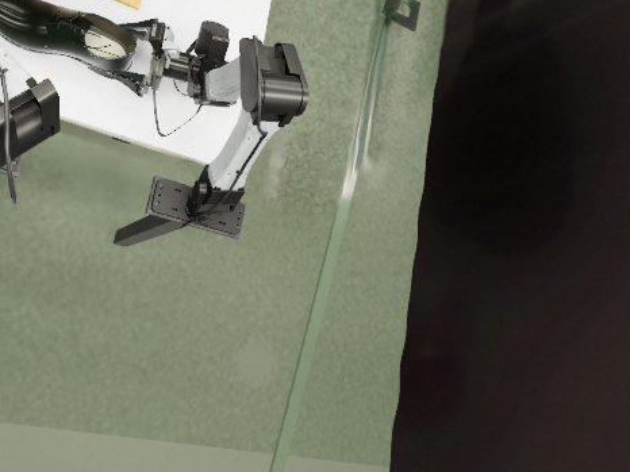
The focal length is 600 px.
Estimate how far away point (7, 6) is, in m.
1.090
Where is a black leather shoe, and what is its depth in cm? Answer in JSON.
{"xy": [27, 25], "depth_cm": 109.5}
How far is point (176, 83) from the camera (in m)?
1.281
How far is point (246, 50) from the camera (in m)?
0.939
